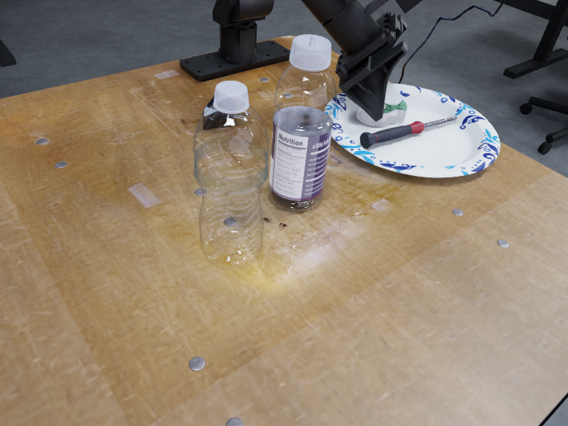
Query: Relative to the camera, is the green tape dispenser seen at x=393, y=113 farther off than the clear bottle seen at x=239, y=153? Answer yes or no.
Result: Yes
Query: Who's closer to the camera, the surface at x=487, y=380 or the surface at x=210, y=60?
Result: The surface at x=487, y=380
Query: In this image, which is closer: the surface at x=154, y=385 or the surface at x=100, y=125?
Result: The surface at x=154, y=385
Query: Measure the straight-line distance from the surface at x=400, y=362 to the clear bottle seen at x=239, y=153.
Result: About 228mm
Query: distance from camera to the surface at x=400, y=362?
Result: About 414mm
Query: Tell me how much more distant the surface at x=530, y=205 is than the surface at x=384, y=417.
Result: About 220mm
